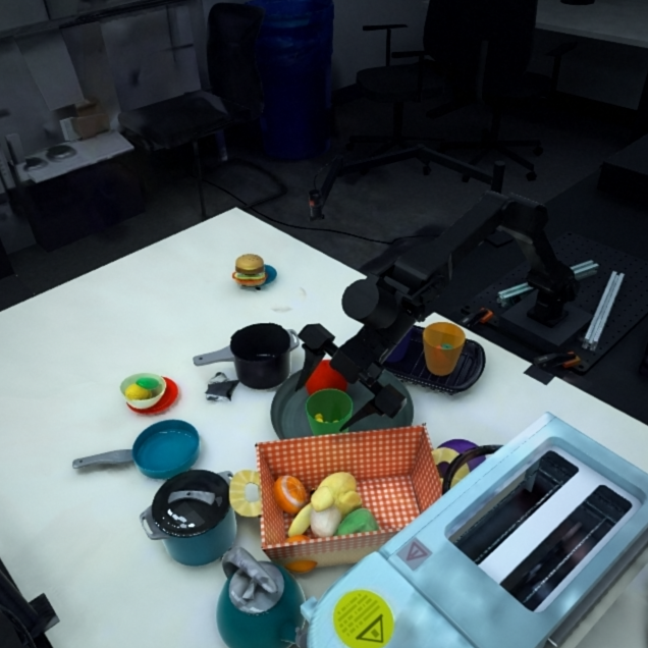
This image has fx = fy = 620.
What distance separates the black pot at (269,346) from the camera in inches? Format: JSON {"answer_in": 48.7}
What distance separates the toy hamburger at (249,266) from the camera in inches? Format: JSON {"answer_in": 54.5}
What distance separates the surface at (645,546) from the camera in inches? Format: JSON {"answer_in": 27.4}
